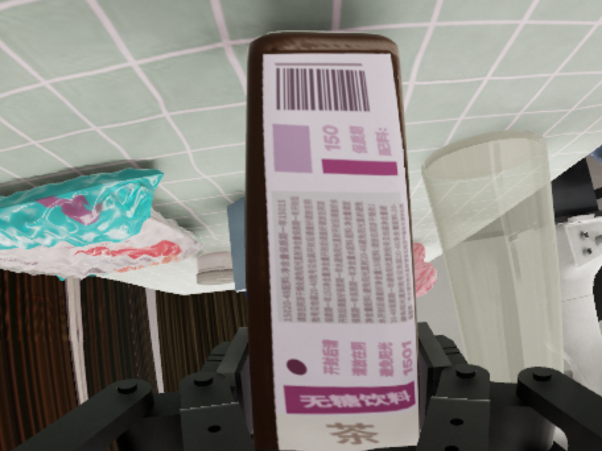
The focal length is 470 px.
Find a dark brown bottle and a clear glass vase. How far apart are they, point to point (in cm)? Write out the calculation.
Dark brown bottle: pixel (362, 259), depth ≈ 12.3 cm
Clear glass vase: pixel (493, 180), depth ≈ 28.9 cm
Gap across the image ≈ 10.5 cm
Depth gap = 28.9 - 12.3 = 16.6 cm
Straight-line distance = √(gap across the image² + depth gap²) = √(10.5² + 16.6²) = 19.6 cm
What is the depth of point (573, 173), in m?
0.778
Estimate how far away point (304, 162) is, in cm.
12.8
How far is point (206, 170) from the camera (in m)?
0.302
